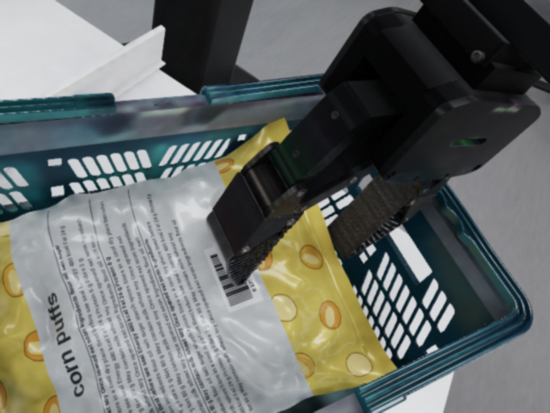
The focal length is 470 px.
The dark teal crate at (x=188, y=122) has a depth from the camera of 11.4 in.
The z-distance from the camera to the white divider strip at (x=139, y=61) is 19.3 in.
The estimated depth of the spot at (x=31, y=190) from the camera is 11.0 in.
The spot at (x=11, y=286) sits 10.0 in from the camera.
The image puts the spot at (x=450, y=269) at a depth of 11.5 in.
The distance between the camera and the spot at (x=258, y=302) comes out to 10.7 in.
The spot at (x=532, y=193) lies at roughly 74.4 in from the camera.
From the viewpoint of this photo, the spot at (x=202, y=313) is 10.3 in away.
